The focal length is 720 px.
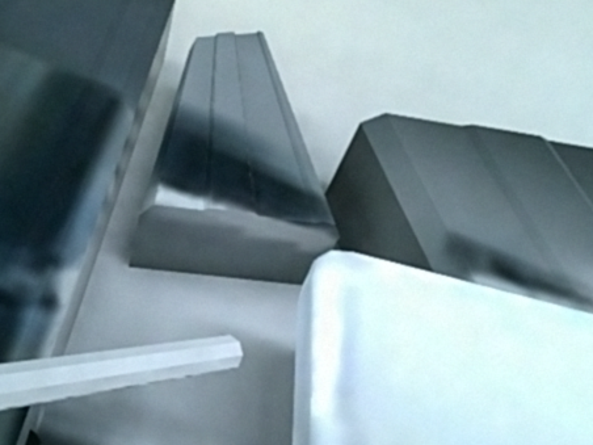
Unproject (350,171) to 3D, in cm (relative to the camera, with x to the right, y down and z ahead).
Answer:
(2.1, -2.1, 30.1)

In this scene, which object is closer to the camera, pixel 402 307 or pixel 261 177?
pixel 402 307

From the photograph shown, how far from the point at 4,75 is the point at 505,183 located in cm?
19.1

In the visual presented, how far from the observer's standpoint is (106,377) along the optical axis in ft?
0.50

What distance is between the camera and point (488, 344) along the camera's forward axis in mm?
203

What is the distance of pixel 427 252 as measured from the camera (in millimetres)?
257

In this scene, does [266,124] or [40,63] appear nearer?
[40,63]

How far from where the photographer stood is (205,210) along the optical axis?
0.25 meters

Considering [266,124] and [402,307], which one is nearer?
[402,307]

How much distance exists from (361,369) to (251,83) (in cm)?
15.5

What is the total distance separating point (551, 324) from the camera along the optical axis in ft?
0.70

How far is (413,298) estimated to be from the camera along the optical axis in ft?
0.68

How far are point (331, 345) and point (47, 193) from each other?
0.351 feet

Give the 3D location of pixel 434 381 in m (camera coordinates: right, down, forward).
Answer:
(0.034, 0.040, 0.191)

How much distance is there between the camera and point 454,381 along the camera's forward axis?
19.3 centimetres

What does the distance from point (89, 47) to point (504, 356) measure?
0.19 metres

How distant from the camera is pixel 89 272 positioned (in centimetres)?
26.0

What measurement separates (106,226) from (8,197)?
0.198 ft

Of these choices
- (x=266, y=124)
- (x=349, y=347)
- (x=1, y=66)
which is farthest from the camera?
(x=266, y=124)

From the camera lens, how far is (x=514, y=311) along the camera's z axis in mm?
212

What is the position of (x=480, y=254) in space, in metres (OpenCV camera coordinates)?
(0.060, 0.010, 0.255)

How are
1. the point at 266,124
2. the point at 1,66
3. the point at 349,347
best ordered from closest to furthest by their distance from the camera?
the point at 349,347 → the point at 1,66 → the point at 266,124

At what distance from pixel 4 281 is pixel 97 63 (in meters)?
0.11
